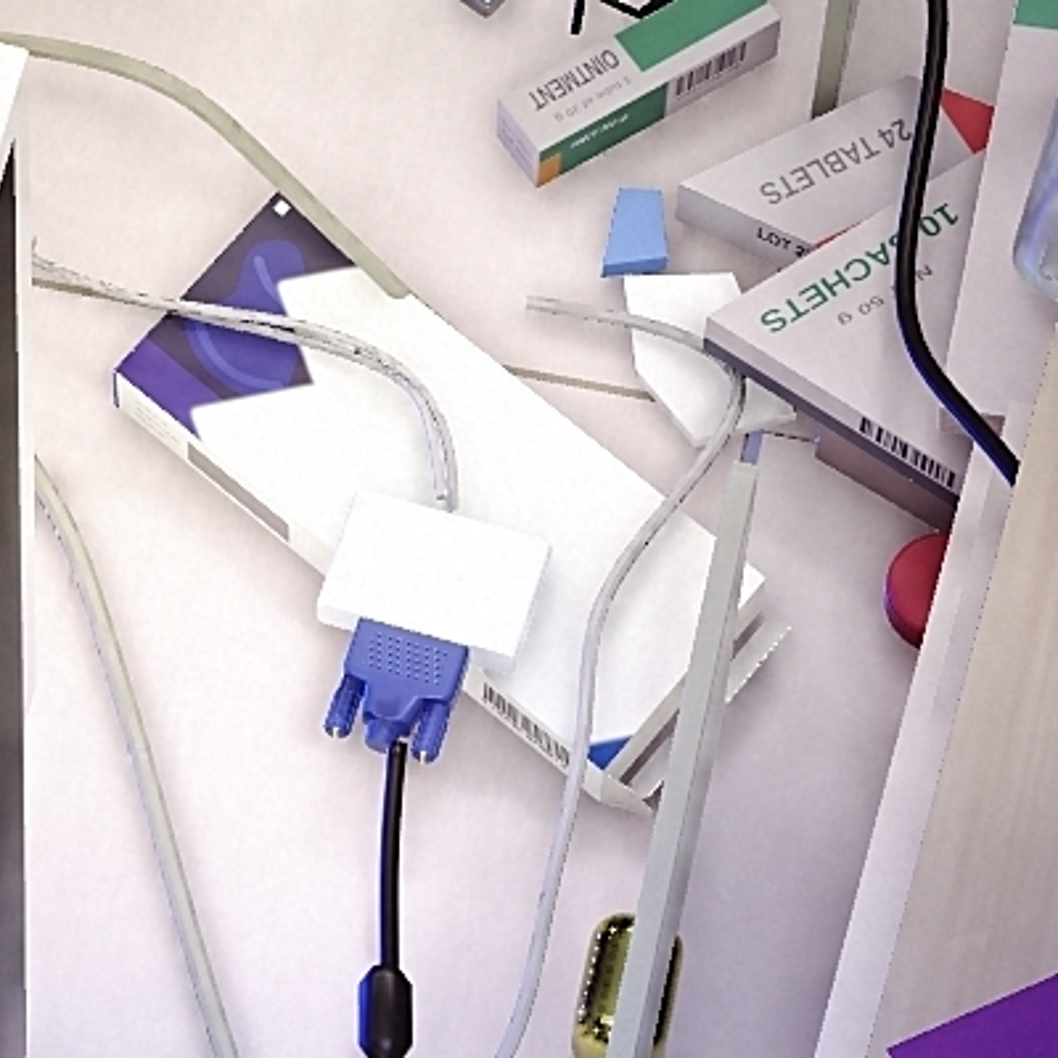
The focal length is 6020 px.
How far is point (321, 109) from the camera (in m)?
1.77
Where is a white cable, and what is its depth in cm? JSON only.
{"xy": [525, 1014], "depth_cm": 152.1}
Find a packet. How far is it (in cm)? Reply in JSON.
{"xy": [847, 456], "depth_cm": 170.6}
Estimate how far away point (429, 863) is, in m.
1.66
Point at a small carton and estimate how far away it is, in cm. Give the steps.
Position in the image: (617, 67)
Opposite edges: (615, 34), (662, 118)
Apparent size = sqrt((662 - 615)^2 + (118 - 34)^2) = 96 px
Real size ≈ 2.9 cm
Distance from the camera = focal length * real size / apparent size = 6020 * 2.9 / 96 = 181.9 cm
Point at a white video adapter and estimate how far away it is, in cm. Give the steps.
Position in the image: (466, 577)
Opposite edges: (383, 753), (453, 516)
Apparent size = sqrt((453 - 383)^2 + (753 - 516)^2) = 247 px
Real size ≈ 7.2 cm
Distance from the camera = focal length * real size / apparent size = 6020 * 7.2 / 247 = 175.5 cm
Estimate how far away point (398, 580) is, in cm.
166.5
